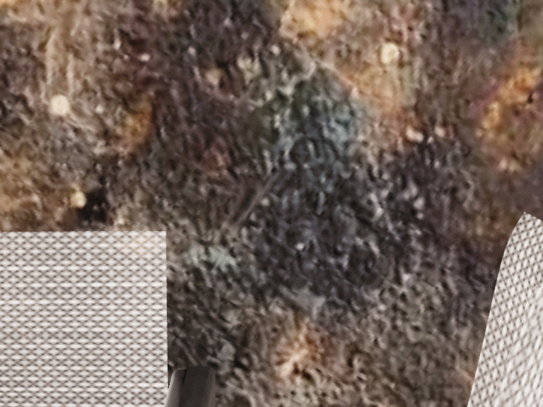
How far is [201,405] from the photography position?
13.7cm

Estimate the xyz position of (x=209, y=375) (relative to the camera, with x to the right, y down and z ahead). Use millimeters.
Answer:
(-16, 45, 153)

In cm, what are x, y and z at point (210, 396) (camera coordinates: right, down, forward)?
(-1.5, 4.7, 14.5)

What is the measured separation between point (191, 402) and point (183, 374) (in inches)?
0.67

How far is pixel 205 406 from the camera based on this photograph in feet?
0.45

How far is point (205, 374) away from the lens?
0.502ft

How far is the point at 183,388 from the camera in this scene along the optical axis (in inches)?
5.70

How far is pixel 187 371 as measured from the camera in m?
0.15

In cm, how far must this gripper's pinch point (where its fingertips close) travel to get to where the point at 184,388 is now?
2.0

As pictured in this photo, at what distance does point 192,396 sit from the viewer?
14.1 centimetres

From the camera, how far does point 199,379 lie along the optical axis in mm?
150

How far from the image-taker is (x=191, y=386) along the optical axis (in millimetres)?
146

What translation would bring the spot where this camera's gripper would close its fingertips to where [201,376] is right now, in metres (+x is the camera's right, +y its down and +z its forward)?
(0.003, -0.010, -0.011)

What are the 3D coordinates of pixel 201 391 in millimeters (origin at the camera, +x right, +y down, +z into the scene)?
(-17, 46, 144)

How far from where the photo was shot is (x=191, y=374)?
0.500 feet
